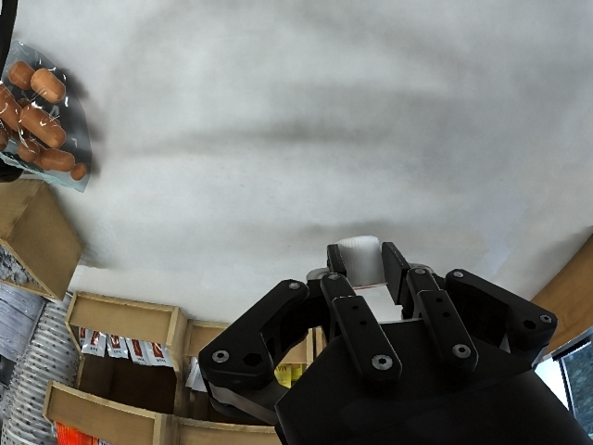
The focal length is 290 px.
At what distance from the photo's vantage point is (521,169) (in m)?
0.158

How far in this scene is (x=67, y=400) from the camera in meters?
0.214

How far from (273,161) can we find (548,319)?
156 millimetres

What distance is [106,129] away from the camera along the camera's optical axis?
0.451 feet

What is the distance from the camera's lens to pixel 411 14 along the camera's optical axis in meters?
0.096

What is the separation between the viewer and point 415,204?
0.187 meters

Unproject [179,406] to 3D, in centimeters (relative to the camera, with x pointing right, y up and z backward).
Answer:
(-14.6, -22.9, -28.6)

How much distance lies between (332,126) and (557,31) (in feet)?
0.480

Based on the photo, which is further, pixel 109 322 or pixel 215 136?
pixel 109 322

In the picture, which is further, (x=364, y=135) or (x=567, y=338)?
(x=567, y=338)

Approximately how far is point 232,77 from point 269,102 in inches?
0.88

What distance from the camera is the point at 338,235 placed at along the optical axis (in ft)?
0.694

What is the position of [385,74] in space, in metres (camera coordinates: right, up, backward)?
(0.043, 0.071, -0.120)

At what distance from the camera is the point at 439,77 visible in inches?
4.64

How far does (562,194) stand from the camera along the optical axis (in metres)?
0.173

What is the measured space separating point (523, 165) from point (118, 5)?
25.9 cm

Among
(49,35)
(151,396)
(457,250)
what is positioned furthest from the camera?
(151,396)
